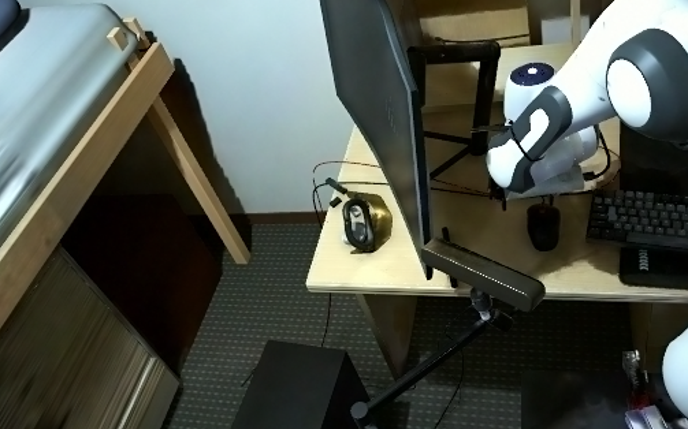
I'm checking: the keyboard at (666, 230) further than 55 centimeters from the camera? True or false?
true
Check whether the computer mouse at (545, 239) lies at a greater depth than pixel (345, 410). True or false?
false
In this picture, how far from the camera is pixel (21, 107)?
154 centimeters
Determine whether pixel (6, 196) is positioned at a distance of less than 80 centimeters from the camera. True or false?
false
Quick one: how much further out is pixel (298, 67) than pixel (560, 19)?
31 centimeters
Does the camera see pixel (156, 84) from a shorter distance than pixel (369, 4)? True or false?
false
